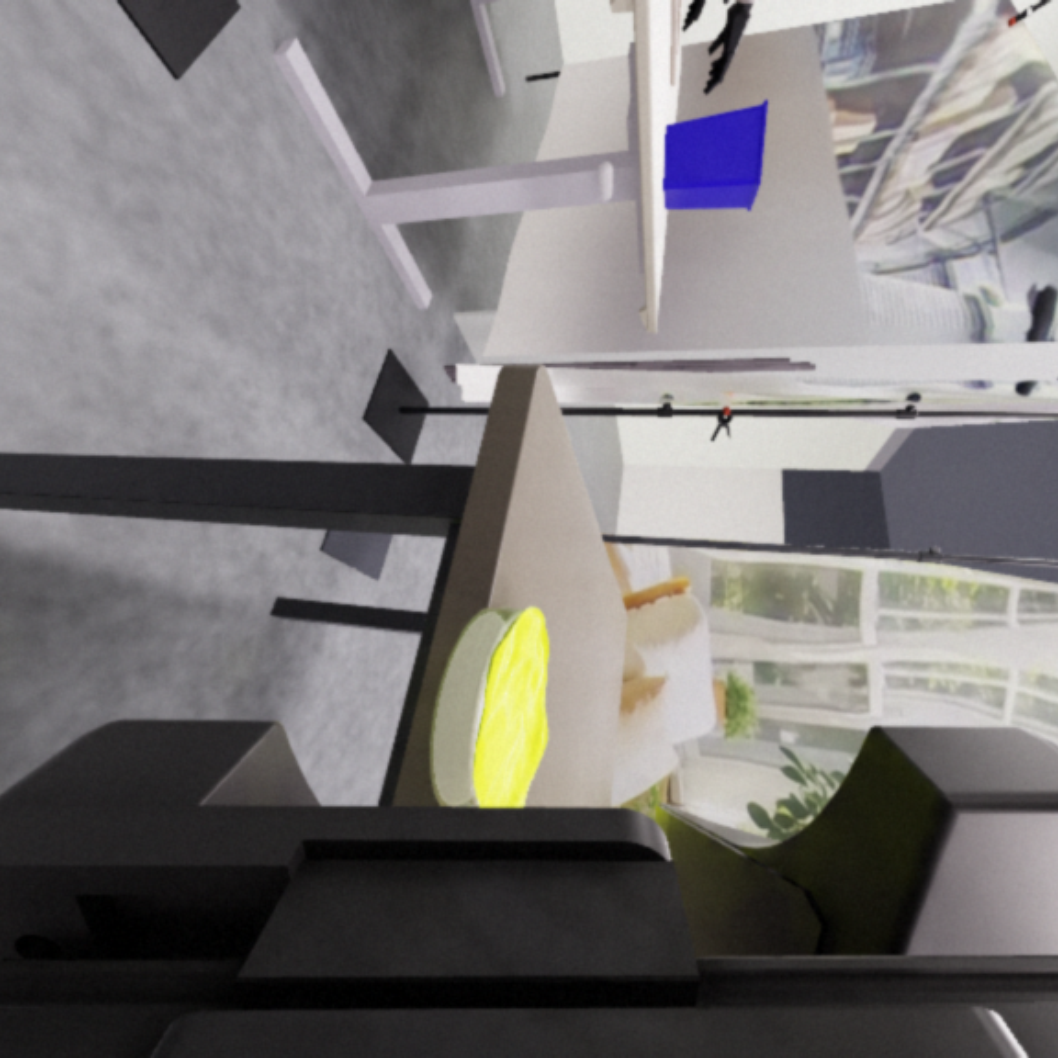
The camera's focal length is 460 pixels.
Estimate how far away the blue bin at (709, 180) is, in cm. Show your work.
True size ≈ 24.4 cm
Edge pixels: (665, 153), (762, 155)
Size in pixels = √((762 − 665)² + (155 − 153)²) = 97 px
Distance = focal length × true size / size in pixels = 460 × 24.4 / 97 = 115.7 cm
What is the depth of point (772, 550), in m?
1.011
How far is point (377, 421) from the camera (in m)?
1.265
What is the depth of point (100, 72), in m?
0.646
